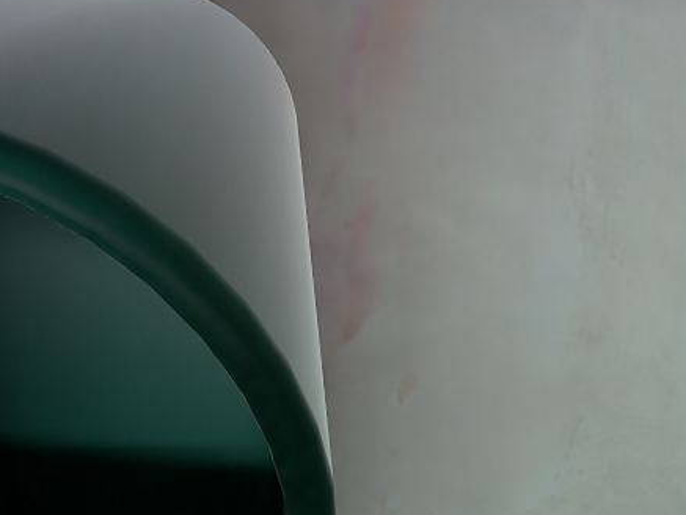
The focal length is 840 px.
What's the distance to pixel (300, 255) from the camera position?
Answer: About 6.4 centimetres
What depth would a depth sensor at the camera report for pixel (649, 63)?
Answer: About 19.2 centimetres
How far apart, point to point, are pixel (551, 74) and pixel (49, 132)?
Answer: About 16.8 centimetres
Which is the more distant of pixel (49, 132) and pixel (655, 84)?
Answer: Pixel (655, 84)
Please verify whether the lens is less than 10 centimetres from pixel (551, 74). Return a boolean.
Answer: False
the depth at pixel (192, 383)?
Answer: About 14.5 centimetres
